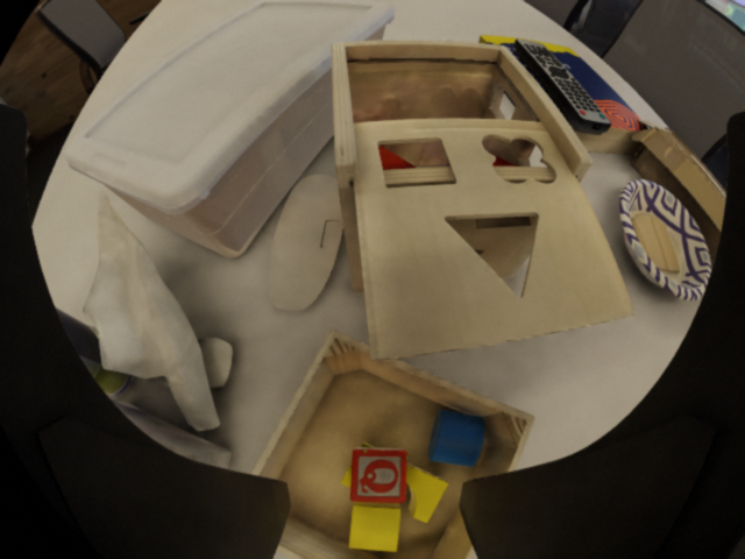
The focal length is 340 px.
1. How far does the clear plastic bin at x=236, y=195 sit to either side of the jaws? Round it. Spell it out.
Ten centimetres to the left
2. How far does the patterned paper plate at x=695, y=268 sit to either side of the jaws? Round it. Spell it out.
Thirty-seven centimetres to the right
3. How far does the wooden toy box at x=427, y=99 sit to either side of the jaws? Round it. Spell it out.
Five centimetres to the right
4. How far does pixel x=217, y=71 sit to either side of the jaws? Round it. Spell it out.
Fourteen centimetres to the left
